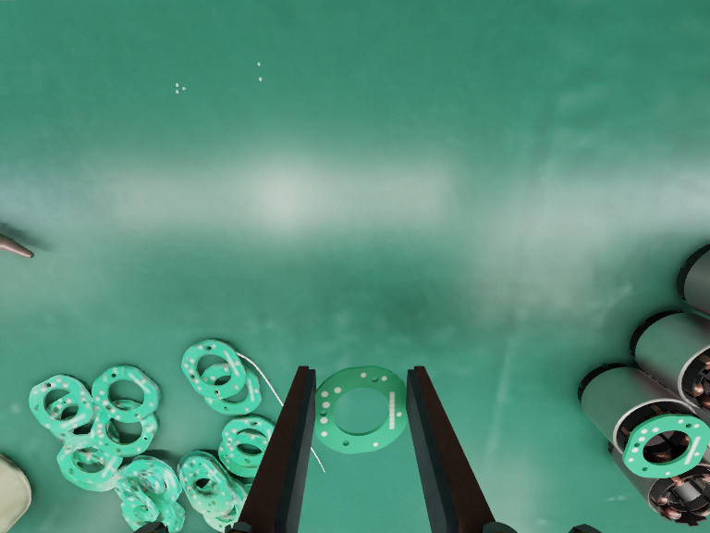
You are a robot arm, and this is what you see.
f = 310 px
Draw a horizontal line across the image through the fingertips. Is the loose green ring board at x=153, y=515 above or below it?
below
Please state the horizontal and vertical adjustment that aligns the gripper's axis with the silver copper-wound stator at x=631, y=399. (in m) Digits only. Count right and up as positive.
(0.153, -0.034)
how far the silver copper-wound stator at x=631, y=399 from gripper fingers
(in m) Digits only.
0.159
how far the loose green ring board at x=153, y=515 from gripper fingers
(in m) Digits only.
0.231
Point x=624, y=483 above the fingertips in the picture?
no
